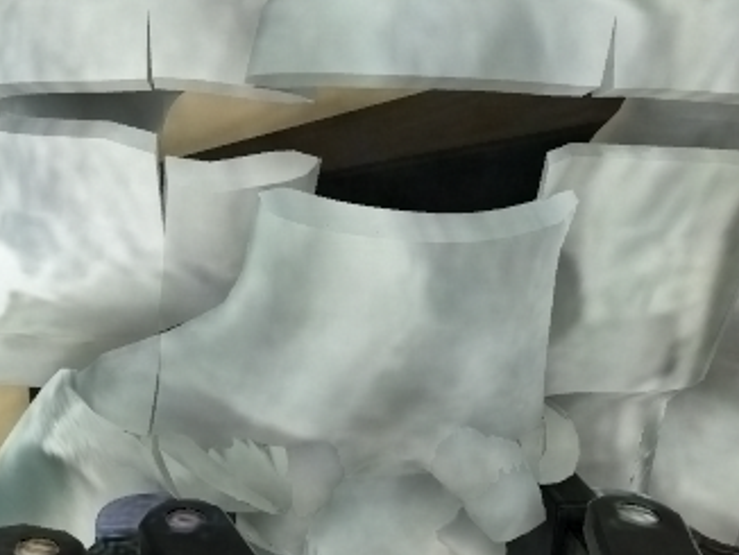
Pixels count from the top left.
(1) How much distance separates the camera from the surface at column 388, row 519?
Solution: around 14.8 cm
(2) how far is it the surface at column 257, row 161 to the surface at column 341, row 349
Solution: around 2.8 cm
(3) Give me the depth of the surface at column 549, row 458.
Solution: around 14.5 cm
